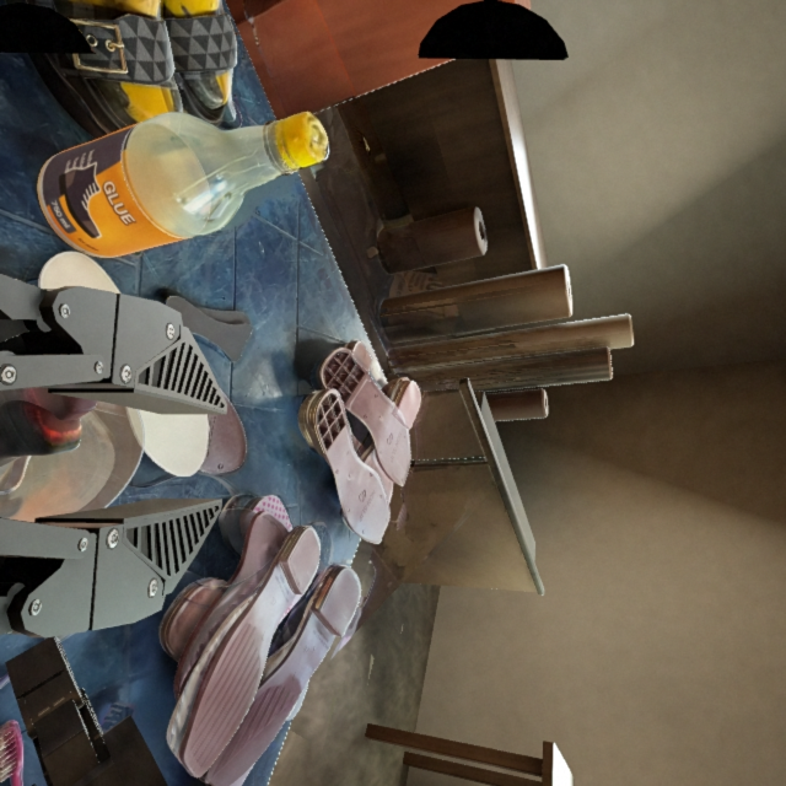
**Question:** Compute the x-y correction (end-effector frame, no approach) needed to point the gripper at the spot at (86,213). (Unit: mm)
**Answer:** left: 166 millimeters and up: 190 millimeters

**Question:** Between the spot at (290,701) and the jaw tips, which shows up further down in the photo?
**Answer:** the spot at (290,701)

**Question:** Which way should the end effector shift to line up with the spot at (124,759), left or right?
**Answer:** left

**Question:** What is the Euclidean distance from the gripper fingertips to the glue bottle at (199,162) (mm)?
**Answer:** 256 millimeters

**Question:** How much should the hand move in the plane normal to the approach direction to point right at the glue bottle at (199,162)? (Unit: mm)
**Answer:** left: 65 millimeters and up: 211 millimeters

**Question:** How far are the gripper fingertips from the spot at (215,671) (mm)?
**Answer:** 353 millimeters

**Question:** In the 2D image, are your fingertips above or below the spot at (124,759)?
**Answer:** above

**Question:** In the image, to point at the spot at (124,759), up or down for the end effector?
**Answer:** down

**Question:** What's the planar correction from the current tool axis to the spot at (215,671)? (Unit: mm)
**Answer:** left: 94 millimeters and down: 193 millimeters

